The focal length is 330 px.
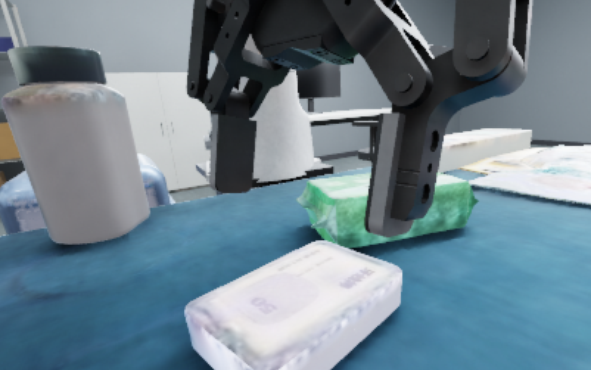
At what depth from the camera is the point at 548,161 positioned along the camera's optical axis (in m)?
0.41

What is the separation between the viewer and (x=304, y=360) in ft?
0.36

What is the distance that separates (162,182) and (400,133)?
1.578 feet

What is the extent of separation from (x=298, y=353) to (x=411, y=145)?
0.256 feet

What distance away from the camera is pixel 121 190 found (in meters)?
0.29

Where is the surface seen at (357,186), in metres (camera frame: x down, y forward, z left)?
(0.003, 0.251, -0.048)

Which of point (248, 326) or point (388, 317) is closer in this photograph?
point (248, 326)

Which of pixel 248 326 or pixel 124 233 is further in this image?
pixel 124 233

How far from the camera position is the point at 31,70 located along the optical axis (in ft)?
0.85

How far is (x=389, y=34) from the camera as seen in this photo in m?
0.10

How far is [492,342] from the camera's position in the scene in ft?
0.43

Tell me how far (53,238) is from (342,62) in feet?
0.93

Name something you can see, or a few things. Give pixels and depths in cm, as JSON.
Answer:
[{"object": "small white box", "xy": [307, 322], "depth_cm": 12.3}]

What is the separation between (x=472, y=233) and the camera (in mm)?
246

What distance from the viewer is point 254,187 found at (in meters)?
0.45

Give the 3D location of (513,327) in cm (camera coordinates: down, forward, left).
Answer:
(6.6, 14.1, -10.1)

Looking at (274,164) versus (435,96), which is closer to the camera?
(435,96)

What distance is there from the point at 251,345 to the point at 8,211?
0.47m
